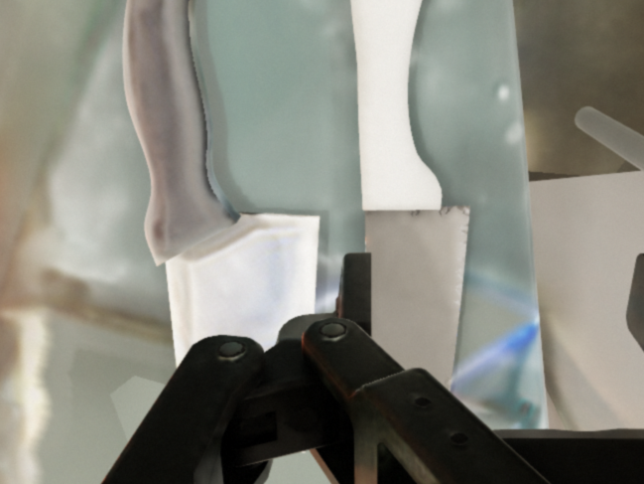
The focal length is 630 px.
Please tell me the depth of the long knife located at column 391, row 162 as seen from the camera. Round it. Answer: 0.28 m or so.
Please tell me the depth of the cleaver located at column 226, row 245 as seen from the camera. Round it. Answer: 0.31 m or so.
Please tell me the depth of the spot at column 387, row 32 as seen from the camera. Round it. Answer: 0.26 m or so.
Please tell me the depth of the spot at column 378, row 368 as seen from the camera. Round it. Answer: 0.11 m or so.
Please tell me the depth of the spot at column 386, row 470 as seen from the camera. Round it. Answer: 0.10 m or so.
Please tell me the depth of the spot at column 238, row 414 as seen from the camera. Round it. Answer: 0.11 m or so.
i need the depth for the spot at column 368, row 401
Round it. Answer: Maybe 0.09 m.
